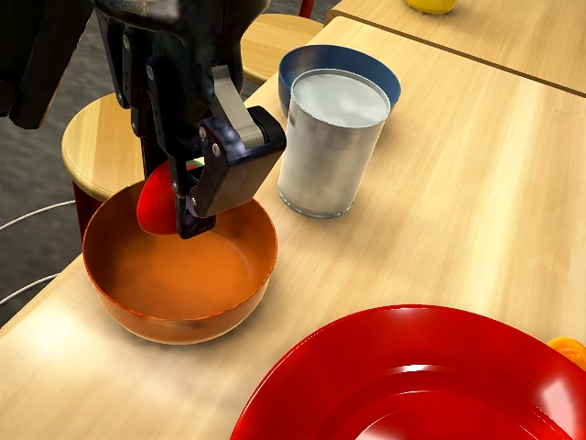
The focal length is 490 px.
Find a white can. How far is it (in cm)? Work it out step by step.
Location: (323, 170)
Opposite edges: (323, 218), (344, 70)
Apparent size = √((344 − 323)² + (218 − 70)²) = 149 px
True size ≈ 11.8 cm
Distance = focal length × true size / apparent size = 490 × 11.8 / 149 = 38.8 cm
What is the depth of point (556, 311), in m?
0.38
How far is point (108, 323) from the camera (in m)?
0.31
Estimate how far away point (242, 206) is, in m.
0.35
